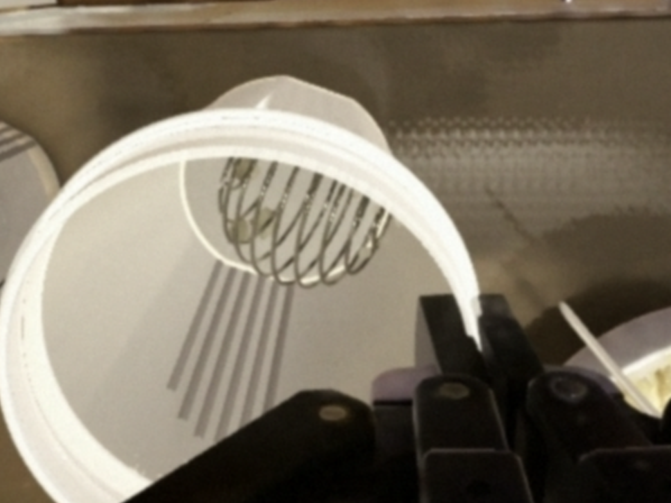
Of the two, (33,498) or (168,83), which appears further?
(33,498)

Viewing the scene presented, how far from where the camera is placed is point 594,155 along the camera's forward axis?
0.320m

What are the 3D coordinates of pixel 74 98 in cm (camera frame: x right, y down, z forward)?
(-9.9, -5.8, 31.7)

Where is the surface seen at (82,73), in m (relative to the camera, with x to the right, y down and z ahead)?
(-0.095, -0.067, 0.314)

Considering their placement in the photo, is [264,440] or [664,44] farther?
[664,44]

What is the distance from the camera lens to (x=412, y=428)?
125mm

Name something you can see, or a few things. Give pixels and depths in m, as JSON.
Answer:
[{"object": "white scoop", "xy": [630, 392], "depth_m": 0.260}, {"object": "wire whisk ball", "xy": [361, 253], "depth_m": 0.251}]

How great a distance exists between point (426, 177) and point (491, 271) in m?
0.047

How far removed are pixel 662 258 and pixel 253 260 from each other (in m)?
0.181

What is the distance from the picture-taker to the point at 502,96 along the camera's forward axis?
31.4 centimetres

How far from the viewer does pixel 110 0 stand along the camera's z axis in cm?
120.3

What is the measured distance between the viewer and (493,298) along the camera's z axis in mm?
164

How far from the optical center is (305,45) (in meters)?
0.309

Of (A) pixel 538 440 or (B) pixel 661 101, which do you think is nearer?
(A) pixel 538 440

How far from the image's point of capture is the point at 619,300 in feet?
1.112

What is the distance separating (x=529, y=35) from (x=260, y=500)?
245 millimetres

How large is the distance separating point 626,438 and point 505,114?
219 mm

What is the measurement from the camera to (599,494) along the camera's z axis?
0.330 feet
